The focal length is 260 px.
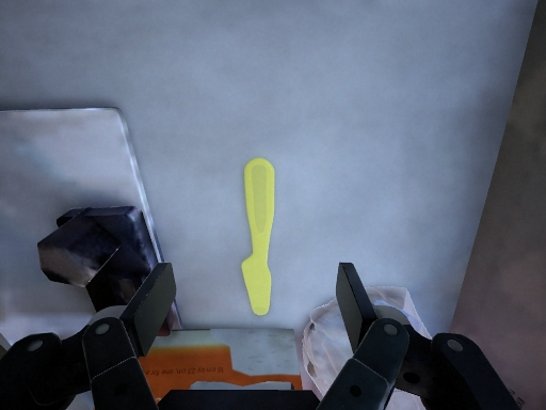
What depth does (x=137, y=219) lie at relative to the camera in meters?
0.20

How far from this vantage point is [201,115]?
17.9 cm

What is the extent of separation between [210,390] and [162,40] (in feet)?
0.60

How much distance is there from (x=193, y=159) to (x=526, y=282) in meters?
0.27

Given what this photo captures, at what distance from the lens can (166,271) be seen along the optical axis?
0.13 m

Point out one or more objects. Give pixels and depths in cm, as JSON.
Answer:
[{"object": "yellow utensil", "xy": [265, 195], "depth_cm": 20.1}]

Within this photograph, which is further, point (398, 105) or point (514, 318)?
point (514, 318)

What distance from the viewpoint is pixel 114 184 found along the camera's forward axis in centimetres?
19.7

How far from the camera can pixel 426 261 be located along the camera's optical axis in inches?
9.39

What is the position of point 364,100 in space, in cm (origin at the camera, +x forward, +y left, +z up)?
(17.4, -6.1, 7.0)

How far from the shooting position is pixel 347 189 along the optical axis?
205mm

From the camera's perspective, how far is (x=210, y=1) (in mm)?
148

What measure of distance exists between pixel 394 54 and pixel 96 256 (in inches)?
9.37

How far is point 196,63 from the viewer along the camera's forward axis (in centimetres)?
16.5

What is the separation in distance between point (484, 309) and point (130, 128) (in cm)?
33.5

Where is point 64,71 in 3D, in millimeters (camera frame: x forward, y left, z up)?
(167, 135, 86)

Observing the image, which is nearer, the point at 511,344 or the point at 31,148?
the point at 31,148

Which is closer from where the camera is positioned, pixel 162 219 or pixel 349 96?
pixel 349 96
